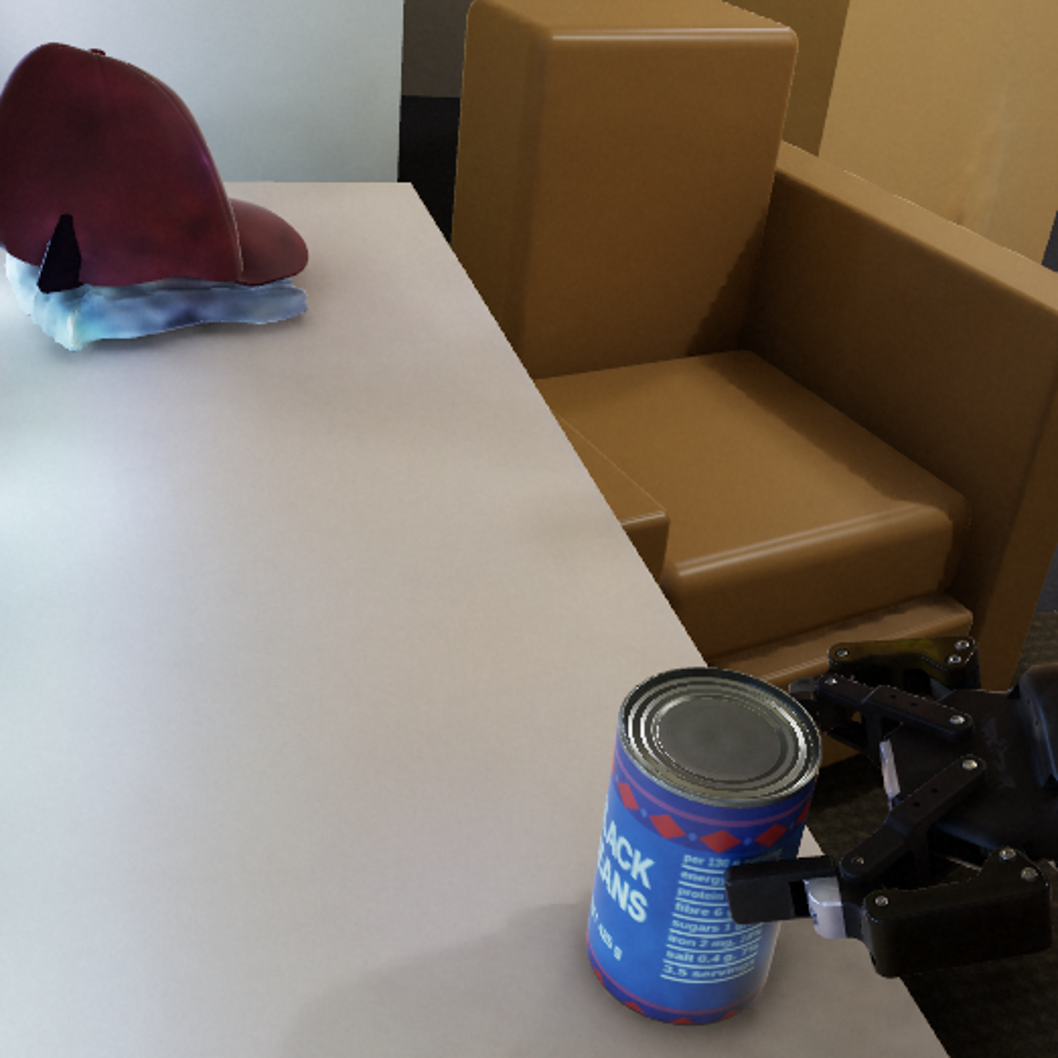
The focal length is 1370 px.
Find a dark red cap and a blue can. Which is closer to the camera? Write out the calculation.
Dark red cap: pixel (128, 179), depth ≈ 92.6 cm
Blue can: pixel (722, 775), depth ≈ 47.3 cm
Comparison: 47.3 < 92.6
Closer: blue can
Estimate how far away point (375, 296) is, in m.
1.082
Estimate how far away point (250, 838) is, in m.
0.573
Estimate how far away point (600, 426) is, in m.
1.695
